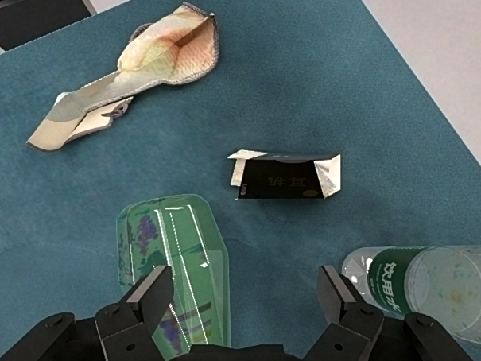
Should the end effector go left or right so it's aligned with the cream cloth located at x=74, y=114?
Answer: left
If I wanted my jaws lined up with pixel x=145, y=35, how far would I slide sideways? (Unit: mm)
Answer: 126mm to the left
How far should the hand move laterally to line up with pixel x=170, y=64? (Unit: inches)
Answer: 3.8in to the left
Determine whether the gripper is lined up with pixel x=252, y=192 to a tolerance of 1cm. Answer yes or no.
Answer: no
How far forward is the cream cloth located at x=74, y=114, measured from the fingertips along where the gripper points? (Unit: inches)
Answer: roughly 6.6in
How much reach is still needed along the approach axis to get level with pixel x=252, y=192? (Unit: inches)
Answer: roughly 4.9in
